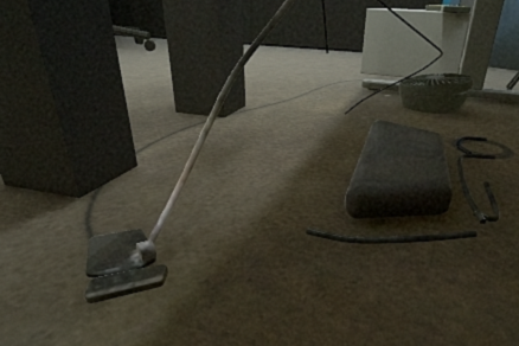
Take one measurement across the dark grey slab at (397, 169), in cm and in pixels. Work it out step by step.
Actual size ≈ 14.6 cm
Edges: (355, 169), (447, 169)
Apparent size = 447 − 355 = 92 px
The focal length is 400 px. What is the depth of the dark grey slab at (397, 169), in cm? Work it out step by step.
Depth = focal length × actual size ÷ apparent size = 400 × 14.6 ÷ 92 = 63.5 cm
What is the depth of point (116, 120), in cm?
64.0
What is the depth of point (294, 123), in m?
0.994
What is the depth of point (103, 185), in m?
0.637
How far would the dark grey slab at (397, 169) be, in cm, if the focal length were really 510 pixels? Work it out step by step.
Depth = focal length × actual size ÷ apparent size = 510 × 14.6 ÷ 92 = 80.9 cm
